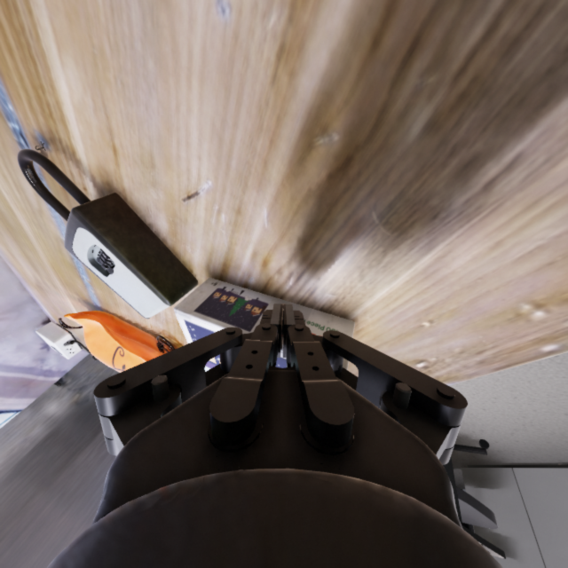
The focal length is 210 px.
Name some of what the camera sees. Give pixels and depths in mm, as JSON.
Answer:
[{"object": "orange drawstring bag", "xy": [110, 332], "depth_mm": 391}]

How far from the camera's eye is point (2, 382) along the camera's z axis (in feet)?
2.12

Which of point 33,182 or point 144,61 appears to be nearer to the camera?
point 144,61

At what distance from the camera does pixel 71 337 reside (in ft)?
2.23

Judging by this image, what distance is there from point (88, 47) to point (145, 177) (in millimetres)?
74

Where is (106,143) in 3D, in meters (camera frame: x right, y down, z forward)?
(-0.146, -0.115, 0.172)

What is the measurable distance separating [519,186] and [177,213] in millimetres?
225

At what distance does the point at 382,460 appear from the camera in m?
0.05

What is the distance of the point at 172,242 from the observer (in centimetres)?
21.5

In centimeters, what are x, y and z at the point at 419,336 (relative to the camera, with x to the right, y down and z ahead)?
(10.9, 4.3, 16.9)

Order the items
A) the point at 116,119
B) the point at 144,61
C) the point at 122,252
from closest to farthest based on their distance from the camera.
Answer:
1. the point at 144,61
2. the point at 116,119
3. the point at 122,252

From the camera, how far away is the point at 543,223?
0.10 metres

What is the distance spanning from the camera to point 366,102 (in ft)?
0.33

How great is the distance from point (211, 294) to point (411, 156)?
0.18 m

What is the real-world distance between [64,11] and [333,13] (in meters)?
0.16

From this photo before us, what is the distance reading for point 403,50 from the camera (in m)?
0.09

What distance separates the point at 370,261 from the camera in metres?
0.15

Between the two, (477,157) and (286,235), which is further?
(286,235)
